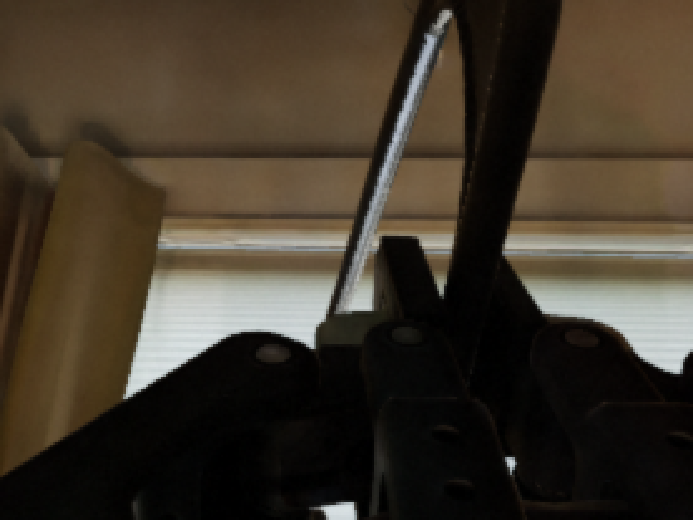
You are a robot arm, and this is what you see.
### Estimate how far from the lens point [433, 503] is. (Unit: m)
About 0.09 m

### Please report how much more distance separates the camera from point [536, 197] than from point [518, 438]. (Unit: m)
About 1.39 m

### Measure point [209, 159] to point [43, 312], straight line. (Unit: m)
About 0.46 m

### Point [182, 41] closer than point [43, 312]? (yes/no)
No

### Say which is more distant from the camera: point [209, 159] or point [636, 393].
Point [209, 159]

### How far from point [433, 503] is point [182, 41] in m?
About 1.75 m

